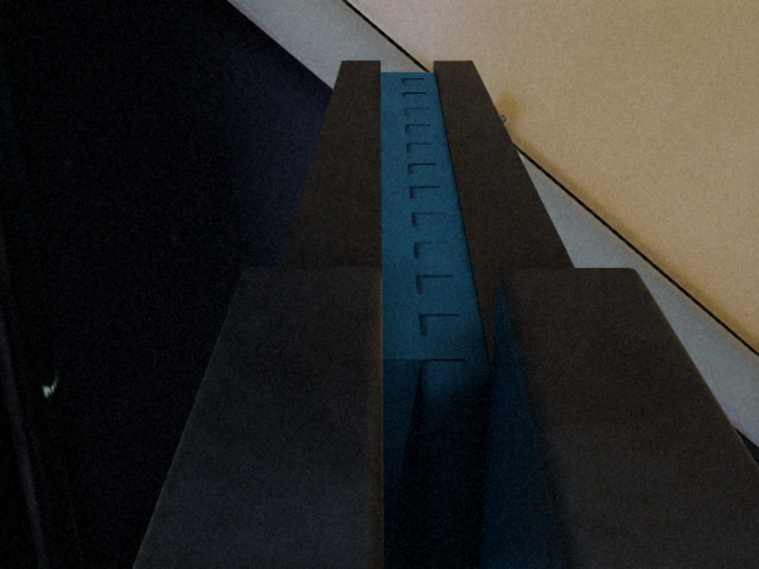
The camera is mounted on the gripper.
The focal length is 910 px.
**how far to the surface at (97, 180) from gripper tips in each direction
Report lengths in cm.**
Move 9.1 cm left, 8.0 cm down and 18.2 cm forward.

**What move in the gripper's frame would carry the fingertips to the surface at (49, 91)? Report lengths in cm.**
The TCP reaches the surface at (49, 91) after a tool-frame translation of 10.4 cm left, 5.4 cm down and 19.0 cm forward.

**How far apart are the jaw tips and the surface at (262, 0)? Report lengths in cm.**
18.2 cm away.

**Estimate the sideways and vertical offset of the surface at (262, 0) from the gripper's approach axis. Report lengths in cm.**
The sideways and vertical offset from the gripper's axis to the surface at (262, 0) is 3.5 cm left and 2.4 cm down.

